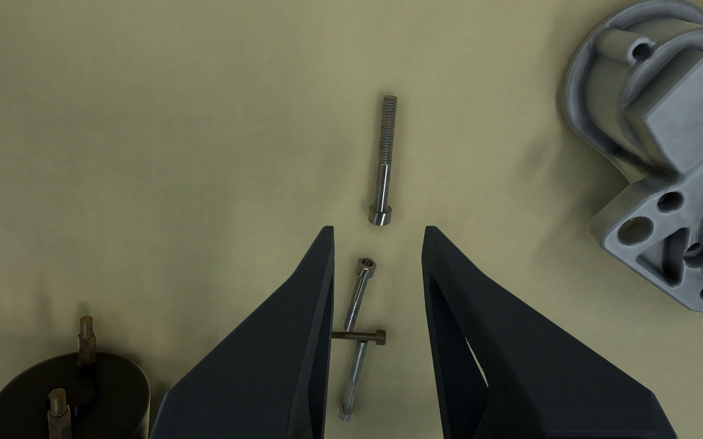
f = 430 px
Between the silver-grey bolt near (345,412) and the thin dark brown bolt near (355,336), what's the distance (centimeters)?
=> 5.2
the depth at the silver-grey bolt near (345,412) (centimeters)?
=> 22.8
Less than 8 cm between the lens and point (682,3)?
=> no
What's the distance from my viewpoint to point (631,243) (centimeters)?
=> 14.3
